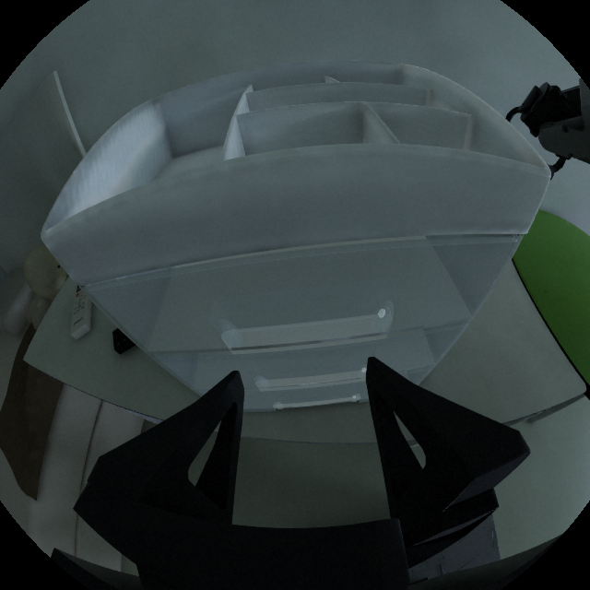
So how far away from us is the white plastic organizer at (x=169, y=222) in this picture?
6.8 centimetres.
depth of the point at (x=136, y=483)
3.4 centimetres.
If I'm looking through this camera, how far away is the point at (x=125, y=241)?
7.1 centimetres.
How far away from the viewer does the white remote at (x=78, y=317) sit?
33.5 centimetres.
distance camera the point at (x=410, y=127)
9.3 centimetres.
